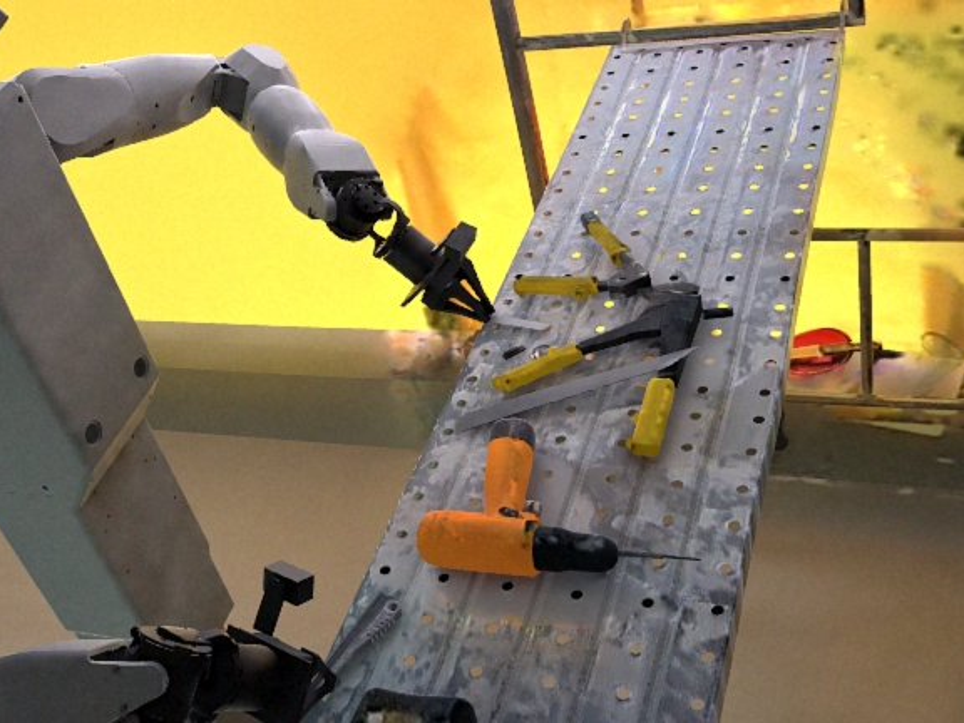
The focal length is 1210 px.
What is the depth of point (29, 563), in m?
1.630
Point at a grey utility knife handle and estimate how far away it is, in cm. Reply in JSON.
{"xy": [369, 631], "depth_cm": 120.7}
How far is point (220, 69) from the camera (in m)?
1.803
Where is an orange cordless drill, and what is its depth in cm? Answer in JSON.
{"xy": [487, 533], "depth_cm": 121.2}
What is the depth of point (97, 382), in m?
1.446
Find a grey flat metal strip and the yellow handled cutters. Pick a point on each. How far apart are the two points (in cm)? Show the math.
Grey flat metal strip: at (484, 417), depth ≈ 142.2 cm
Yellow handled cutters: at (531, 285), depth ≈ 156.6 cm
Difference in the image plane ≈ 17.8 cm
Depth difference = 156.6 - 142.2 = 14.4 cm
Total distance = √(difference in the image plane² + depth difference²) = √(17.8² + 14.4²) = 22.9 cm
